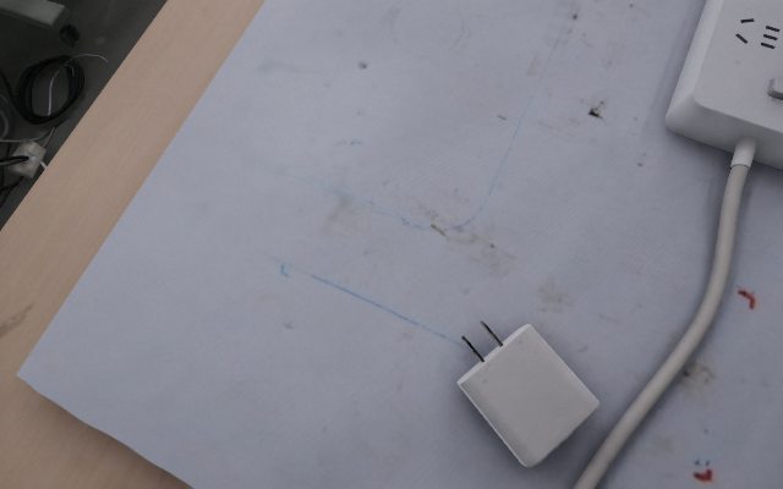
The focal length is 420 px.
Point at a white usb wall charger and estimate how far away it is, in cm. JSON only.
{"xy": [541, 384], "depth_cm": 19.9}
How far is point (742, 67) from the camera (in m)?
0.238
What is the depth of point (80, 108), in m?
1.098
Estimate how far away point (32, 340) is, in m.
0.266
